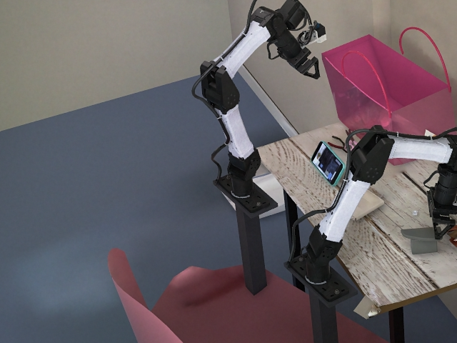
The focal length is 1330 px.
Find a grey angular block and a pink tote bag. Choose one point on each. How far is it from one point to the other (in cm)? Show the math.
Grey angular block: pixel (424, 239), depth ≈ 362.3 cm
Pink tote bag: pixel (405, 88), depth ≈ 422.9 cm
Gap in the image plane ≈ 45.2 cm
Depth gap = 422.9 − 362.3 = 60.6 cm
Total distance = √(gap in the image plane² + depth gap²) = √(45.2² + 60.6²) = 75.6 cm
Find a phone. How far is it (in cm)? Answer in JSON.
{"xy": [334, 171], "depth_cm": 396.5}
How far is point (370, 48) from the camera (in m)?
4.317
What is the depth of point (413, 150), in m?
3.421
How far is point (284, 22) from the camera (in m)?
3.774
